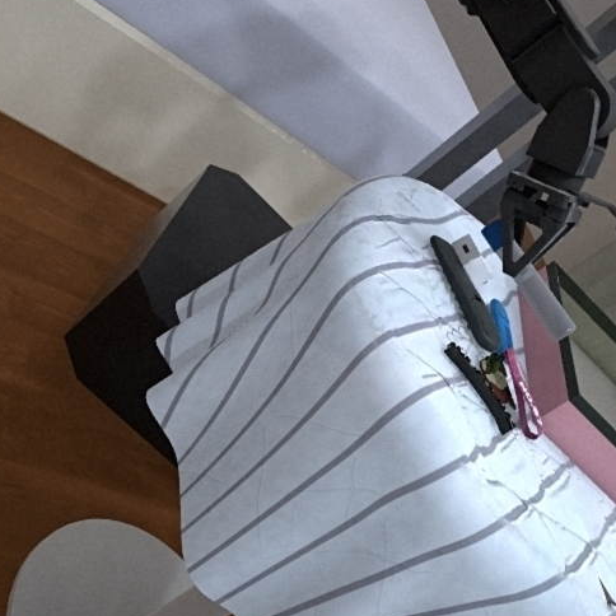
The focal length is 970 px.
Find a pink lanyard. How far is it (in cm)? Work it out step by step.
Pixel: (498, 379)
Edge pixels: (493, 352), (529, 438)
Size in pixels = sqrt((529 - 493)^2 + (438 - 352)^2) = 93 px
Physical size: about 9.4 cm
Distance from the camera = focal length * physical size / size in pixels = 970 * 9.4 / 93 = 98.0 cm
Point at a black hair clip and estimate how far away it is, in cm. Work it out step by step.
Pixel: (456, 358)
Edge pixels: (450, 343), (510, 430)
Size in pixels = sqrt((510 - 450)^2 + (430 - 343)^2) = 106 px
Physical size: about 10.0 cm
Distance from the camera = focal length * physical size / size in pixels = 970 * 10.0 / 106 = 91.5 cm
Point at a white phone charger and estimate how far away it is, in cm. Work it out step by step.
Pixel: (476, 269)
Edge pixels: (459, 238), (485, 283)
Size in pixels = sqrt((485 - 459)^2 + (283 - 238)^2) = 52 px
Physical size: about 6.2 cm
Distance from the camera = focal length * physical size / size in pixels = 970 * 6.2 / 52 = 115.7 cm
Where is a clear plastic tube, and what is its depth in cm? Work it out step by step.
Pixel: (535, 281)
Edge pixels: (521, 272), (566, 335)
Size in pixels = sqrt((566 - 521)^2 + (335 - 272)^2) = 77 px
Physical size: about 7.8 cm
Distance from the camera = focal length * physical size / size in pixels = 970 * 7.8 / 77 = 98.3 cm
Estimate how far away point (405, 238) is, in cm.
107.3
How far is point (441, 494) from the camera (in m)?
0.83
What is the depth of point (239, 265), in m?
1.14
